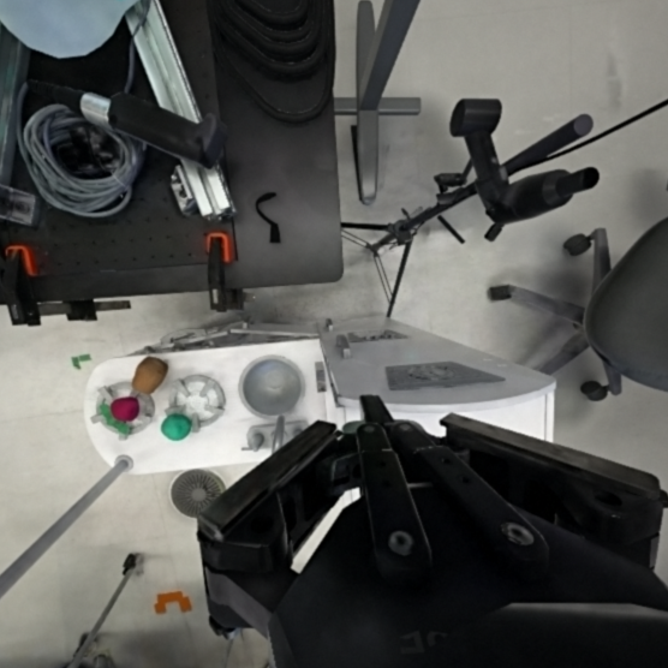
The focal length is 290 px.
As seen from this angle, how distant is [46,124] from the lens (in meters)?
0.329

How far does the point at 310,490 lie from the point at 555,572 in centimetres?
7.7

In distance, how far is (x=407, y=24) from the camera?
0.679 meters

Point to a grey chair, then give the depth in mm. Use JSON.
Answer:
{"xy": [646, 332], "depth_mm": 741}

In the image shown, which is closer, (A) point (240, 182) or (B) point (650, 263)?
(A) point (240, 182)

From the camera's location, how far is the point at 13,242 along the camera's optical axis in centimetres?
37.0

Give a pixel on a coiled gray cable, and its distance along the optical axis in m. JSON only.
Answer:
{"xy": [37, 132], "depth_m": 0.334}

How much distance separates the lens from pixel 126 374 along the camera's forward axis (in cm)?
66.7

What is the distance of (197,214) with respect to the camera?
0.390 meters

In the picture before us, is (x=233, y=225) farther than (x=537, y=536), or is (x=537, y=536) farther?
(x=233, y=225)

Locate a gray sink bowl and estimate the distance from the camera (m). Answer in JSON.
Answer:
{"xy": [268, 375], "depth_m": 0.766}

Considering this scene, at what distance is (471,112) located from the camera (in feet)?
0.916

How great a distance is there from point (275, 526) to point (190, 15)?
0.568 metres

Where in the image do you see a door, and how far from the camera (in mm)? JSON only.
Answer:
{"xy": [405, 381], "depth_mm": 353}

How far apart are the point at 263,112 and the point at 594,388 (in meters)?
1.557

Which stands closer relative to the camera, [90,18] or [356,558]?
[356,558]

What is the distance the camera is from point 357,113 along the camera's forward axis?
101.2 cm

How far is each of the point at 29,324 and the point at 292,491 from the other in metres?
0.500

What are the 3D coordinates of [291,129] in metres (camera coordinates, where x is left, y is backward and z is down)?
(0.064, -0.396, -0.287)

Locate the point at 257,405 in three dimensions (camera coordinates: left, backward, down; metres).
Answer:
(0.202, -0.733, 0.182)

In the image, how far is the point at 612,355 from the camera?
74.7 centimetres
